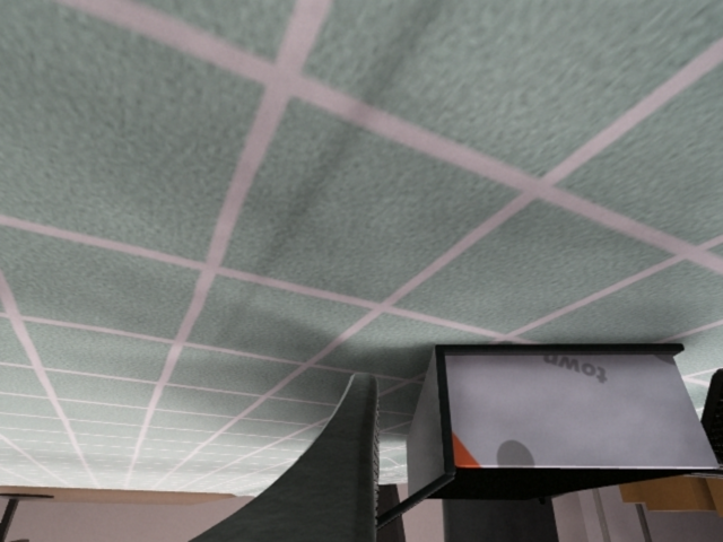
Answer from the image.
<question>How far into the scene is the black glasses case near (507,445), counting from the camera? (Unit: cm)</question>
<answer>About 10.9cm.</answer>
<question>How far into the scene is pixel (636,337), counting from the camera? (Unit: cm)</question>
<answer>About 11.5cm.</answer>
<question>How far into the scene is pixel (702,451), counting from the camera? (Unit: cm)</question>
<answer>About 10.6cm.</answer>
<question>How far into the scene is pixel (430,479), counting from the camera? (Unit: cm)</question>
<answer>About 13.2cm.</answer>
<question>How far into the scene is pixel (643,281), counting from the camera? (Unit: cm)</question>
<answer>About 8.9cm.</answer>
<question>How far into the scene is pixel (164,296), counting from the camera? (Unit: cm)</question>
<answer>About 9.7cm.</answer>
